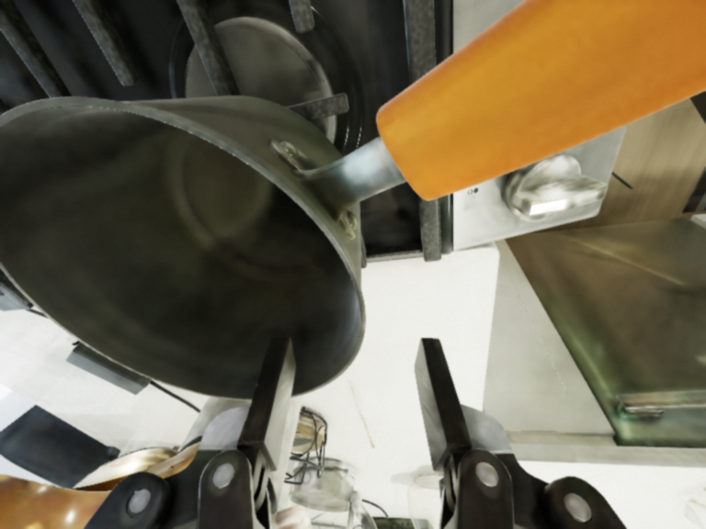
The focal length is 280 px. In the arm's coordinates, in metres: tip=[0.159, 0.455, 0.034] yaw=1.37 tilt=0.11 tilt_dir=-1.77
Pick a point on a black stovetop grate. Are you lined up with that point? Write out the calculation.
Black stovetop grate: at (209, 44)
Spot straight below the gripper: (358, 312)
Error right in the picture: about -0.097 m
Error up in the picture: about 0.098 m
Picture right, in the arm's axes = (cos(yaw), sin(yaw)) = (cos(1.37), sin(1.37)) = (0.199, 0.980)
Picture up, in the arm's axes = (-sin(yaw), cos(yaw)) = (-0.980, 0.199)
Move = error right * picture right + error up * picture up = -0.097 * (0.199, 0.980) + 0.098 * (-0.980, 0.199) = (-0.115, -0.076) m
Target = tip + move = (0.159, 0.455) + (-0.115, -0.076) = (0.044, 0.379) m
Length of the move = sqrt((-0.115)^2 + (-0.076)^2) = 0.138 m
Lined up (within 0.02 m)? 0.138 >= 0.02, so no
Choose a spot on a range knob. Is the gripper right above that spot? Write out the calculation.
Range knob: at (535, 194)
Spot straight below the gripper: (358, 312)
Error right in the picture: about 0.116 m
Error up in the picture: about 0.013 m
Picture right, in the arm's axes = (cos(yaw), sin(yaw)) = (cos(1.37), sin(1.37)) = (0.199, 0.980)
Picture up, in the arm's axes = (-sin(yaw), cos(yaw)) = (-0.980, 0.199)
Move = error right * picture right + error up * picture up = 0.116 * (0.199, 0.980) + 0.013 * (-0.980, 0.199) = (0.010, 0.116) m
Target = tip + move = (0.159, 0.455) + (0.010, 0.116) = (0.169, 0.571) m
Length of the move = sqrt(0.010^2 + 0.116^2) = 0.116 m
Lined up (within 0.02 m)? 0.116 >= 0.02, so no
